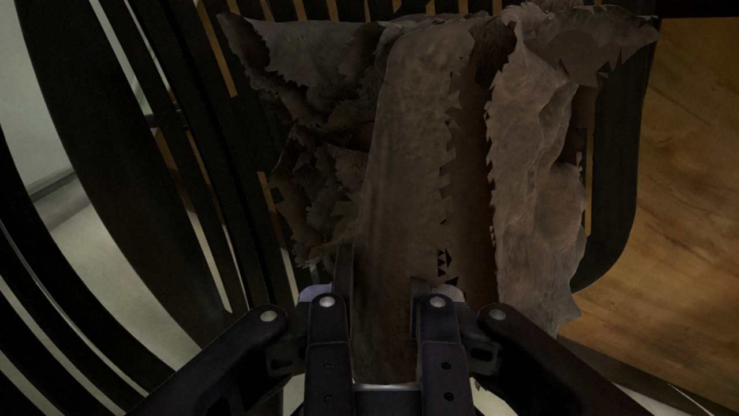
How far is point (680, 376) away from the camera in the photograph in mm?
1182

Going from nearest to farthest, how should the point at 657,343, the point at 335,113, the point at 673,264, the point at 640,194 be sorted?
the point at 335,113 < the point at 640,194 < the point at 673,264 < the point at 657,343

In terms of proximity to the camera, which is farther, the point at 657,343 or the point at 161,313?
the point at 657,343

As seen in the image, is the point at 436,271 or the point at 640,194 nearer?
the point at 436,271

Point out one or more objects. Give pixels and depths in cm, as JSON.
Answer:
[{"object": "black chair", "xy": [79, 69], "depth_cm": 30.6}]

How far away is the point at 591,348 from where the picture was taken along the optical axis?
3.651 feet

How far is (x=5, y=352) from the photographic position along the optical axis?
20.7 centimetres

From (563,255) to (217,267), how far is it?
1.084ft

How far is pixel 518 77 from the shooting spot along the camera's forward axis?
139 mm

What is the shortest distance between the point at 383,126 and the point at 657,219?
106.2 cm

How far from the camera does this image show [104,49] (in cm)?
31.3

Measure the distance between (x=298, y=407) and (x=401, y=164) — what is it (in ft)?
0.283

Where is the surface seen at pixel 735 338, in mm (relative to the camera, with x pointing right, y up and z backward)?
(1062, -377, -1128)

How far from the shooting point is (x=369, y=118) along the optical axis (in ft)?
0.831

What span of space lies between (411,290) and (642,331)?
49.53 inches

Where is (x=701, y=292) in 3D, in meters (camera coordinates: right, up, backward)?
(0.895, -0.226, -1.048)

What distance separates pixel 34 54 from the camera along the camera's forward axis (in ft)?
0.953

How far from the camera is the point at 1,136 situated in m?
0.238
